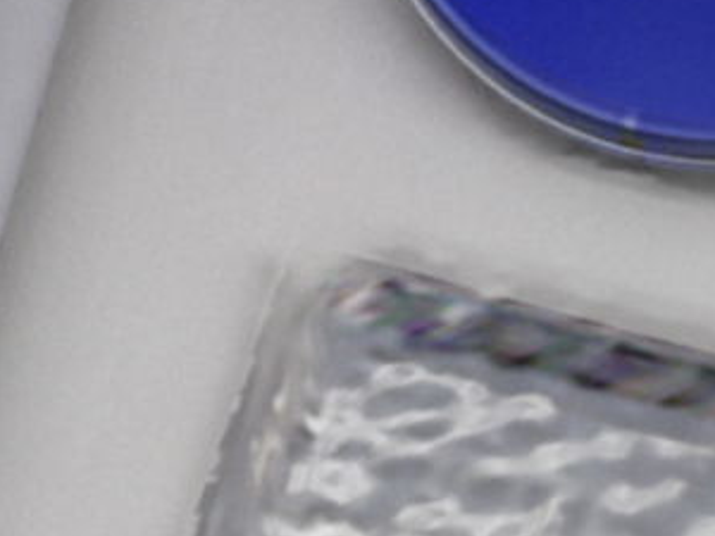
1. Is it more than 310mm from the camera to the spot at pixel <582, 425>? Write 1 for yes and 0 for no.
1
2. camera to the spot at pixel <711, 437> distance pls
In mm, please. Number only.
555
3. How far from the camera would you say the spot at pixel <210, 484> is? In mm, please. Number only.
573
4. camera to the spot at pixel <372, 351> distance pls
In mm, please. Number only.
561
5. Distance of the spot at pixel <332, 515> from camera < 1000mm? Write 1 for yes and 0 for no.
1
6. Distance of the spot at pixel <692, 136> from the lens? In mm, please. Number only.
551
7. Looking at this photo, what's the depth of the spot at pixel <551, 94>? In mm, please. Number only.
553
